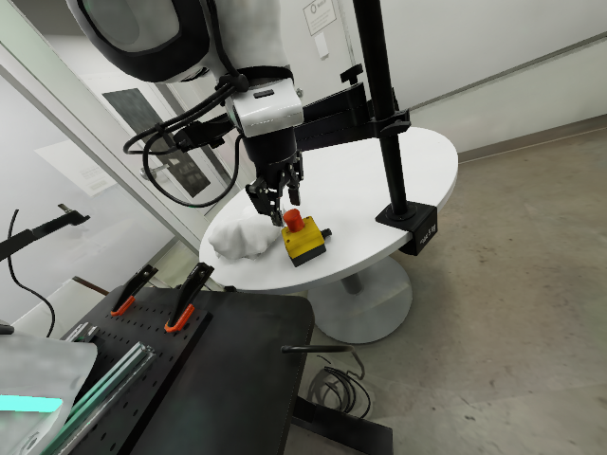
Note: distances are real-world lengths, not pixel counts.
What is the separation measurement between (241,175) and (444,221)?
179.0 cm

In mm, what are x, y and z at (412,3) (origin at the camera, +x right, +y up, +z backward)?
(623, 1286, -1088)

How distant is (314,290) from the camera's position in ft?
3.927

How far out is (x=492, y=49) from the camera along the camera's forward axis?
44.29 inches

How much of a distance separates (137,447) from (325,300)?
0.985 m

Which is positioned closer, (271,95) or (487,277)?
(271,95)

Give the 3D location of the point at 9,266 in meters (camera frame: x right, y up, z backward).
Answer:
(-0.713, -0.096, -0.461)

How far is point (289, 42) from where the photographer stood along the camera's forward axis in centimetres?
133.7

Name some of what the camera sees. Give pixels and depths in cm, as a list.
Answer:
- emergency stop button (300,231): 38.0 cm

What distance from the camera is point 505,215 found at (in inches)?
41.52

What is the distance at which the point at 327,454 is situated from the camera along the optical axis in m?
0.664

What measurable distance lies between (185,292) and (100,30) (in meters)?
0.295

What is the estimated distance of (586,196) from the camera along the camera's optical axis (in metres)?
0.953

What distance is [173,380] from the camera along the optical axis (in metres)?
0.228

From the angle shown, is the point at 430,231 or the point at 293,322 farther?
the point at 430,231

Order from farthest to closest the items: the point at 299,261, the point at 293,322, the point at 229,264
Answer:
1. the point at 229,264
2. the point at 299,261
3. the point at 293,322

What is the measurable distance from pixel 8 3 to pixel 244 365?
1.808 meters

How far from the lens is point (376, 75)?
9.66 inches
